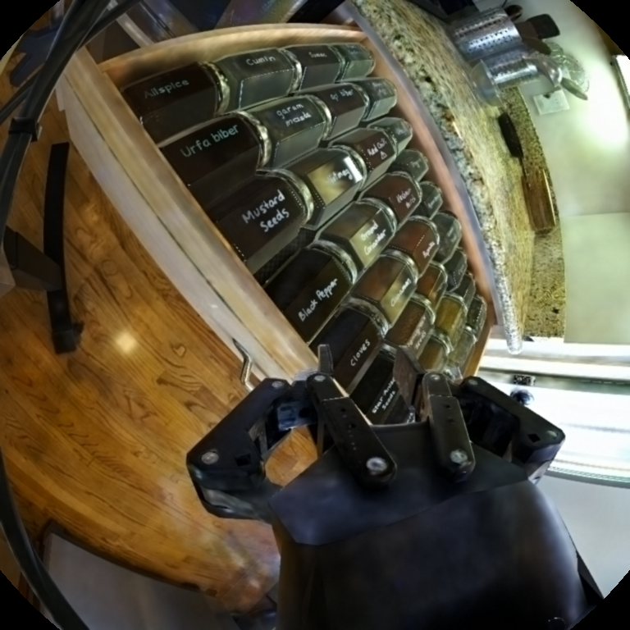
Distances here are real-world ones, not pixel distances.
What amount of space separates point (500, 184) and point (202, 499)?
62.0cm

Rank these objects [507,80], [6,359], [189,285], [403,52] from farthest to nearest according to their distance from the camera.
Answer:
[6,359], [507,80], [403,52], [189,285]

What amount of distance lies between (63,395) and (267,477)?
1048mm

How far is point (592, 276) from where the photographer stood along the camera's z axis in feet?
1.561

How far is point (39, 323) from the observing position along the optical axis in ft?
1.988

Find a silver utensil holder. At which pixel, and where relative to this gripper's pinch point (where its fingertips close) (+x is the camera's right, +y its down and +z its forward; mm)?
[467,49], offset (360, -702, 231)

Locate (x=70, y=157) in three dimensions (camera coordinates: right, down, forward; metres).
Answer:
(-0.887, -0.569, 0.617)

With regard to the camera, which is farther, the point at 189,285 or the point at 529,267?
the point at 529,267

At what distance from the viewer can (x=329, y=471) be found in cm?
7.4

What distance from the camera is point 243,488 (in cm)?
7.0

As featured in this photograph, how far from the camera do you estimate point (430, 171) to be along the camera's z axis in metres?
0.470

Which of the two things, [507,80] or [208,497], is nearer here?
[208,497]

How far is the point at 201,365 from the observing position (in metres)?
0.983

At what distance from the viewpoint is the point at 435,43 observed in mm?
311

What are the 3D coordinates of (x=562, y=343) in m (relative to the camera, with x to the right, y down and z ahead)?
(0.538, 0.062, 0.438)

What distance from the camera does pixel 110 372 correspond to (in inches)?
30.30

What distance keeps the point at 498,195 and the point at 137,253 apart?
1.046 m

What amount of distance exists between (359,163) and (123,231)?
2.904 ft
